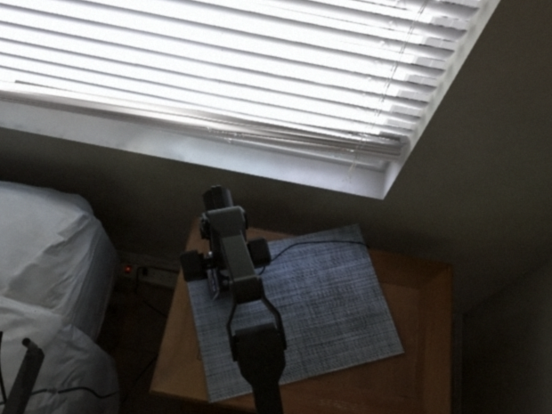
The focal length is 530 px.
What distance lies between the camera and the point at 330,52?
90.1 centimetres

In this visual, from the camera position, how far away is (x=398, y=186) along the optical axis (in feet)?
3.844

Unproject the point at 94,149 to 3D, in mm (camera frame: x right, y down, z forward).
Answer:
(-429, -137, 1250)

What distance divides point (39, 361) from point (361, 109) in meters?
0.700

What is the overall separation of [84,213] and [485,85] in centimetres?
91.0

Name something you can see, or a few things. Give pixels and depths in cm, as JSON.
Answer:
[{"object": "window blinds", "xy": [225, 121], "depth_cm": 112.7}]

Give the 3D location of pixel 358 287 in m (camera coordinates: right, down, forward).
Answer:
(0.196, 0.191, 1.246)

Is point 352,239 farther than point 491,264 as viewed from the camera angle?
No

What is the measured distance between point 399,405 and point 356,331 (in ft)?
0.593

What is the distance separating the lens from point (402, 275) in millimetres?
1271

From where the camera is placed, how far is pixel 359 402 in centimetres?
112.6

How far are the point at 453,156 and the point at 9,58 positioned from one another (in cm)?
90.8

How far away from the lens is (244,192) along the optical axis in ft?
4.318

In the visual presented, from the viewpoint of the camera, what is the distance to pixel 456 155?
1.037 m

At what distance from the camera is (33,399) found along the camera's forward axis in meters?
1.066

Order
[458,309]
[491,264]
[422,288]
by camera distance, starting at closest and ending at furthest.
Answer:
1. [422,288]
2. [491,264]
3. [458,309]

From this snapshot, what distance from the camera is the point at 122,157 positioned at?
1262 millimetres
